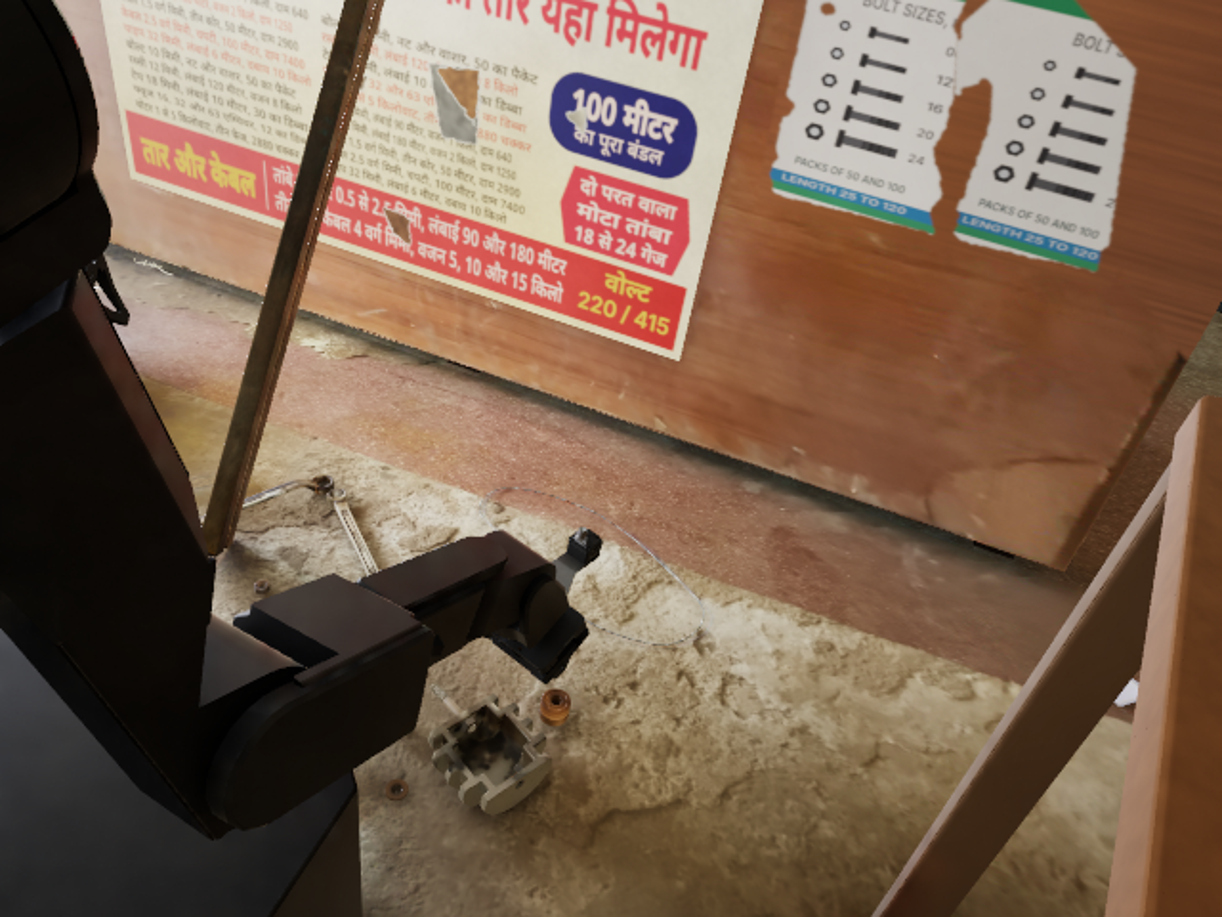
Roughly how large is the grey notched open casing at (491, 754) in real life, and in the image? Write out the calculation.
Actual size ≈ 10.7 cm
Endpoints: (459, 714), (526, 796)
Size in pixels = √((526 - 459)² + (796 - 714)²) = 106 px
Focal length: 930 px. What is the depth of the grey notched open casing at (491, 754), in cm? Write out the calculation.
Depth = focal length · actual size / size in pixels = 930 · 10.7 / 106 = 93.9 cm
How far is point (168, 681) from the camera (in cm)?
44.6
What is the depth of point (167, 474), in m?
0.408
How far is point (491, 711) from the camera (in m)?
0.981
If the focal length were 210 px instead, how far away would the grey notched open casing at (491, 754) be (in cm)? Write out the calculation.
Depth = focal length · actual size / size in pixels = 210 · 10.7 / 106 = 21.2 cm
